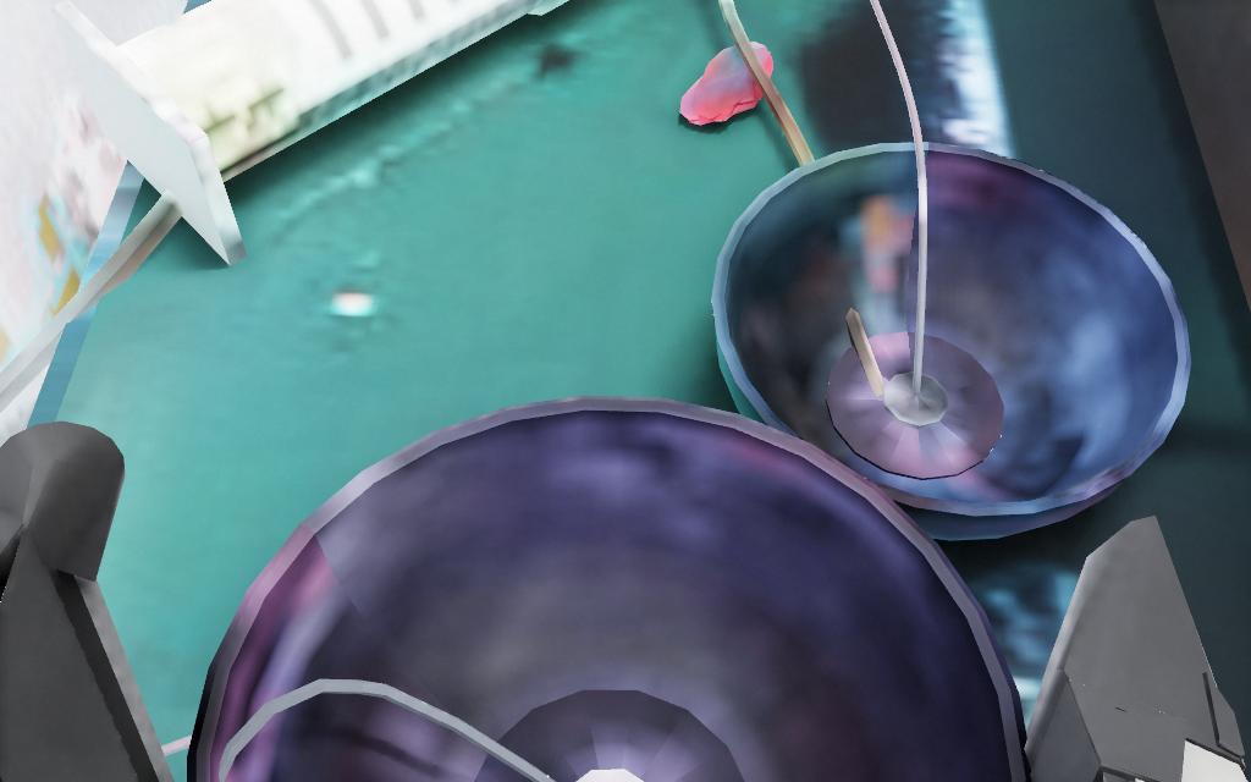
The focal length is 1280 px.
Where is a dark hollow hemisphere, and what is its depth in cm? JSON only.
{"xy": [1025, 374], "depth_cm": 23.6}
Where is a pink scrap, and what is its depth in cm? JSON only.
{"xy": [726, 83], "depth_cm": 28.1}
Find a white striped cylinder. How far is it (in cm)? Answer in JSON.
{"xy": [268, 81], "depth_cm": 24.8}
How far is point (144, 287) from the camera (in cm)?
25.2
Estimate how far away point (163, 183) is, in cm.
26.0
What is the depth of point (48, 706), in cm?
9.7
